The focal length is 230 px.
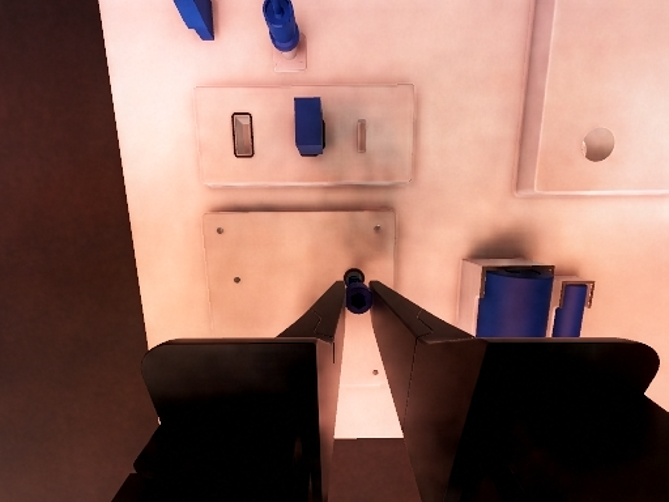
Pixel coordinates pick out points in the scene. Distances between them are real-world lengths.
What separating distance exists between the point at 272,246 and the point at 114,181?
0.357 ft

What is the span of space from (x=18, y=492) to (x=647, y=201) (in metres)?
0.48

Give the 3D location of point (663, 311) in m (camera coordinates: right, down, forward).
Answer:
(0.212, 0.039, 0.147)

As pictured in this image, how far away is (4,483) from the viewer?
0.17m

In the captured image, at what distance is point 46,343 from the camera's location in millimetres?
157

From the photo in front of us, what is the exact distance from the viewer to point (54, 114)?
5.32 inches

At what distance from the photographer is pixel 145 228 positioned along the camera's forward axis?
0.455 feet

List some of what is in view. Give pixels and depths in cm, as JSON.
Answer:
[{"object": "thin blue rod", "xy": [565, 328], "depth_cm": 13.4}, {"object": "small blue stepped cylinder", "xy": [272, 9], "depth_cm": 9.9}]

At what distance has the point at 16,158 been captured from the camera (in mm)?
139

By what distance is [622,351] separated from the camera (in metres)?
0.04

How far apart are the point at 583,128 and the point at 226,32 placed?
195 millimetres

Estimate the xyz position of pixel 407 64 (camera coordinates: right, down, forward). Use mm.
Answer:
(40, -103, 125)

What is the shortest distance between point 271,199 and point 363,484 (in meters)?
0.22

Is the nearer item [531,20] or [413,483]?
[531,20]

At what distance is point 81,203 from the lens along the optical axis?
14.3cm

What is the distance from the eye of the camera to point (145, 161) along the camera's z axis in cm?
13.3

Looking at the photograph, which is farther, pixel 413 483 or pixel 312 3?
pixel 413 483

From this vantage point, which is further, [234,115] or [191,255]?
[191,255]
